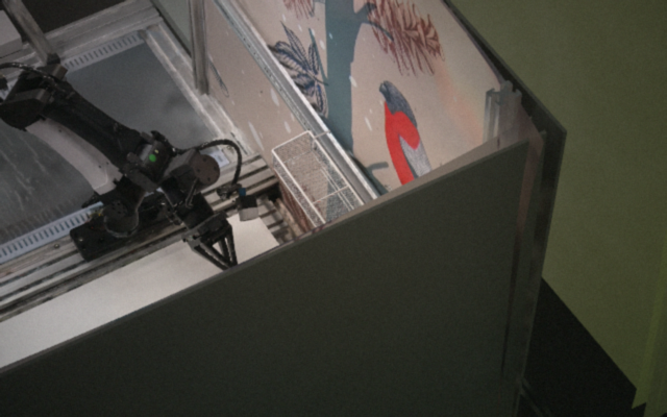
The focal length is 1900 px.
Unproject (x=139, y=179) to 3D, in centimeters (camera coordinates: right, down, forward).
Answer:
(-35.1, -5.2, 343.8)

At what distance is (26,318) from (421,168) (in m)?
0.897

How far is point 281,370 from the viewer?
8.786 feet

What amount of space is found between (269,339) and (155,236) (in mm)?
1079

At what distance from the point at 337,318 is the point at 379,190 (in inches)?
24.88

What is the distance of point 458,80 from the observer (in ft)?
9.103

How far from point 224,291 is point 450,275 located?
0.413m

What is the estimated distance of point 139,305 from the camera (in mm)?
3542

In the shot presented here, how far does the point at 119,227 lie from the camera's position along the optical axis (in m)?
3.595

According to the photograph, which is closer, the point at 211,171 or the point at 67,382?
the point at 67,382

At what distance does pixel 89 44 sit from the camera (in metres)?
3.975

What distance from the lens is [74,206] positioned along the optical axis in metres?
3.692

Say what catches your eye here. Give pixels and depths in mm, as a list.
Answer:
- white wire mesh basket (313, 207): 3228 mm

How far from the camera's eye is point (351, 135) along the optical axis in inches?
128.93

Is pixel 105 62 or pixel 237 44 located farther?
pixel 105 62

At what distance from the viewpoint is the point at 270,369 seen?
8.727 ft

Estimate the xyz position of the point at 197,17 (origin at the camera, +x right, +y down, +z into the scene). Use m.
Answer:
(-0.265, -0.372, 3.704)

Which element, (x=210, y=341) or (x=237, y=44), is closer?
(x=210, y=341)
